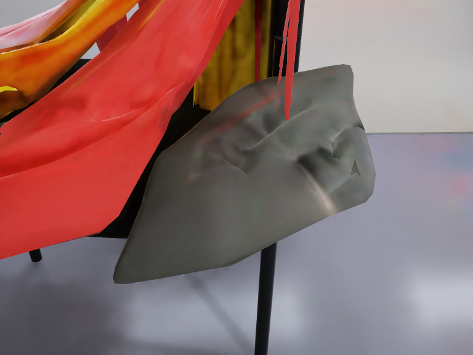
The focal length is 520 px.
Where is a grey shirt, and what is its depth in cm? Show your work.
Pixel: (247, 173)
Opposite edges: (132, 225), (360, 117)
Size in the image = √((360 − 132)² + (225 − 117)²) = 252 px
Physical size ≈ 24.6 cm
Distance = focal length × physical size / size in the image = 520 × 24.6 / 252 = 50.8 cm
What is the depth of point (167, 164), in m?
0.521
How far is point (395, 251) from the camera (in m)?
1.095
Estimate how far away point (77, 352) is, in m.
0.884
